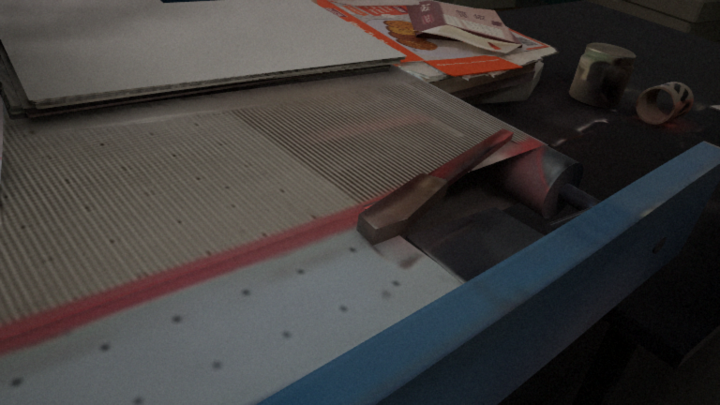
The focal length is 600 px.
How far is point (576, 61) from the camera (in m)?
1.682
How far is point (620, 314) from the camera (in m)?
0.792
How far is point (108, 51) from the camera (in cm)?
75.1
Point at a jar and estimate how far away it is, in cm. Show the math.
Location: (601, 64)
Endpoints: (592, 106), (613, 45)
Size in pixels = sqrt((613 - 592)**2 + (106 - 45)**2) = 65 px
True size ~ 15.3 cm
Depth = focal length * true size / size in pixels = 600 * 15.3 / 65 = 141.2 cm
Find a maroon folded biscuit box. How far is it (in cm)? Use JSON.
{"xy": [440, 27], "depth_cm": 122.9}
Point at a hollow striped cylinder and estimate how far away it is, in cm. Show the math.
Location: (686, 101)
Endpoints: (659, 85), (670, 120)
Size in pixels = sqrt((670 - 659)**2 + (120 - 85)**2) = 37 px
True size ~ 8.1 cm
Depth = focal length * true size / size in pixels = 600 * 8.1 / 37 = 131.4 cm
